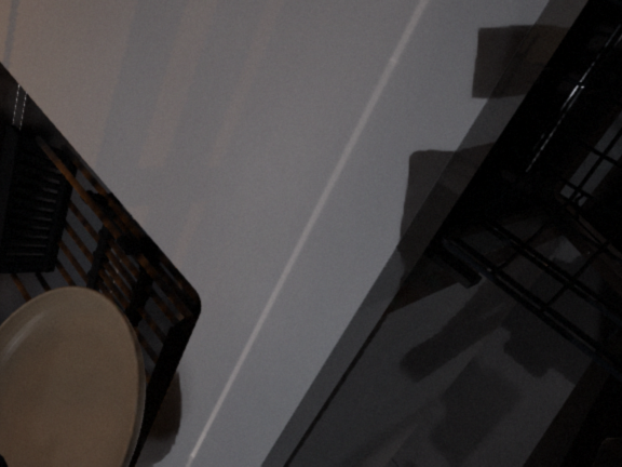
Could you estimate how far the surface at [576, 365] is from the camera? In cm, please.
It's 98.2 cm away.

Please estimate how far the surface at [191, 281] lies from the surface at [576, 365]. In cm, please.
Around 90.1 cm, point to point.

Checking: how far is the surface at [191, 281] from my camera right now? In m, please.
Depth: 0.349 m.

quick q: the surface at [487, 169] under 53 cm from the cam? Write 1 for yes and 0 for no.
0

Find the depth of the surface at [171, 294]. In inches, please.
18.4 in from the camera.

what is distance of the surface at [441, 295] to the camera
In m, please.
Looks like 0.464 m.

